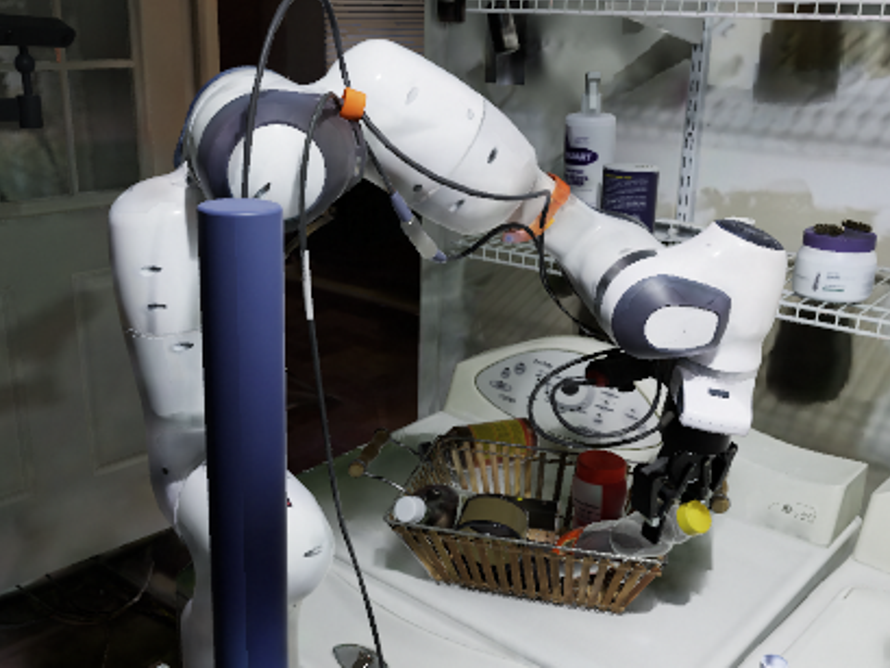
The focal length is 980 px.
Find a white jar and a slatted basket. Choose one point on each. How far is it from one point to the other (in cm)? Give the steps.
White jar: pixel (854, 283), depth ≈ 127.0 cm
Slatted basket: pixel (623, 592), depth ≈ 112.2 cm
Offset across the image ≈ 48.4 cm
Depth offset = 127.0 - 112.2 = 14.8 cm
Total distance = √(offset across the image² + depth offset²) = √(48.4² + 14.8²) = 50.6 cm
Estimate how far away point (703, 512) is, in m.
1.043
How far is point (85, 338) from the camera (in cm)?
243.3
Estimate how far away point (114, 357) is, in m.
2.495
